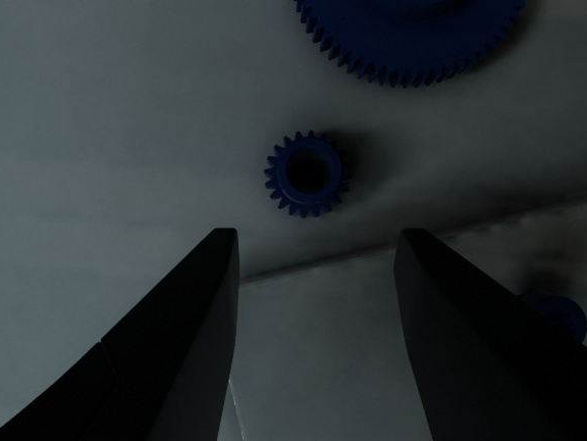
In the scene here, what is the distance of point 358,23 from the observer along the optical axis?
0.121m

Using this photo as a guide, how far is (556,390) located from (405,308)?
35mm

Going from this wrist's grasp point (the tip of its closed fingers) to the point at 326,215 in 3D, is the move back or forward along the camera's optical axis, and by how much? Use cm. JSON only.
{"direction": "forward", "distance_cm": 4.2}

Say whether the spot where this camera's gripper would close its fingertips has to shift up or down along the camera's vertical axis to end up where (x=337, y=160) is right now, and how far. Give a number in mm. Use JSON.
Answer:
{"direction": "up", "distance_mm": 20}

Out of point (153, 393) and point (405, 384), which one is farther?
point (405, 384)

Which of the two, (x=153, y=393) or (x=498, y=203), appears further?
(x=498, y=203)

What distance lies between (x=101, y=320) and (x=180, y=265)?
7.2 centimetres

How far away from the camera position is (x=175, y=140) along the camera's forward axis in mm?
130

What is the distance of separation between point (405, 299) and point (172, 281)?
0.130ft

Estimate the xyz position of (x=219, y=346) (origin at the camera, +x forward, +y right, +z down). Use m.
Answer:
(0.069, -0.011, 0.018)

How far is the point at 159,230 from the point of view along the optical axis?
13.0 centimetres

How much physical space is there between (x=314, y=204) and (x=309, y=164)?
16 mm

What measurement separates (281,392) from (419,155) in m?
0.073

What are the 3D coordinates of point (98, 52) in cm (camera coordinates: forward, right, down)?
(12.9, -5.4, -4.6)

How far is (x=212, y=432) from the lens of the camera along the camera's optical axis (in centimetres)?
6.9

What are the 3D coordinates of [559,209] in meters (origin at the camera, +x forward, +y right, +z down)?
(0.119, 0.066, -0.003)

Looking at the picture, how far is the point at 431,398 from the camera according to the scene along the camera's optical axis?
0.072 m

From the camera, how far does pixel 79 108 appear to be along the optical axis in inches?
5.09

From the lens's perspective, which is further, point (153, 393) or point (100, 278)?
point (100, 278)

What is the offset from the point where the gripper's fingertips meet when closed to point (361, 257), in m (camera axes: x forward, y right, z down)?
(0.028, 0.012, 0.003)

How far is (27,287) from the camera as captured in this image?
0.129 metres

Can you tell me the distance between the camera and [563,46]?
0.132m

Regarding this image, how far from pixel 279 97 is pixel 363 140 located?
2.6cm

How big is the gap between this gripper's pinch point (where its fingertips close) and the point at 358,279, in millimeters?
32

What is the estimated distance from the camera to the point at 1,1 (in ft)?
0.423
